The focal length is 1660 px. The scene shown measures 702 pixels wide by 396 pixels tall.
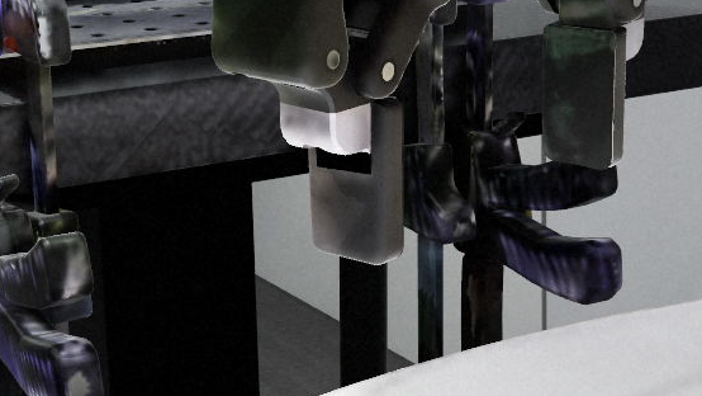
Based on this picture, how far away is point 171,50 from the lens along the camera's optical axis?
736 mm

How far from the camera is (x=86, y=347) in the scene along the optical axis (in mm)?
586

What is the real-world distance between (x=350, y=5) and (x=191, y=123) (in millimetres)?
340

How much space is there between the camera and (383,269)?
81.9 centimetres

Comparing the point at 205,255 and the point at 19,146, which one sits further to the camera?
the point at 205,255

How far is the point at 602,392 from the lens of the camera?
55.3 centimetres

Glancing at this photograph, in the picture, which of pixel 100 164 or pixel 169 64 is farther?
pixel 169 64

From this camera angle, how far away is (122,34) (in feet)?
2.397

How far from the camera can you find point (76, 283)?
1.894ft

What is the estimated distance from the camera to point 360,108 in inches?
13.87

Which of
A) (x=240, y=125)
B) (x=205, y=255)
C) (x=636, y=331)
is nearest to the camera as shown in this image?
(x=636, y=331)

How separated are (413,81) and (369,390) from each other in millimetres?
224

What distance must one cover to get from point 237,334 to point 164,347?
4.0cm

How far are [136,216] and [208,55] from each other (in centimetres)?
9.1

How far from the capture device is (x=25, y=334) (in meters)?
0.612

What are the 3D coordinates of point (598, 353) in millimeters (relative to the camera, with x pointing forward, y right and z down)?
(588, 87, 55)

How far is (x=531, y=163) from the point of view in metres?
2.205

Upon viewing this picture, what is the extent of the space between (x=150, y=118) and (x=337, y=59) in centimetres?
36.5

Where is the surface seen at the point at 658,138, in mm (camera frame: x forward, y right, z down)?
(1973, 365, -70)

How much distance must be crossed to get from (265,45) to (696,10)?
0.544 metres

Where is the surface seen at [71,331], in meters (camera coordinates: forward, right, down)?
(0.840, -0.141, 0.067)

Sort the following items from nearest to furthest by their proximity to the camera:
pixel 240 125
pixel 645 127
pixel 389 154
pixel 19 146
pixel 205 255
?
pixel 389 154
pixel 19 146
pixel 240 125
pixel 205 255
pixel 645 127

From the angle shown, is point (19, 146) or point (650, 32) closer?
point (19, 146)
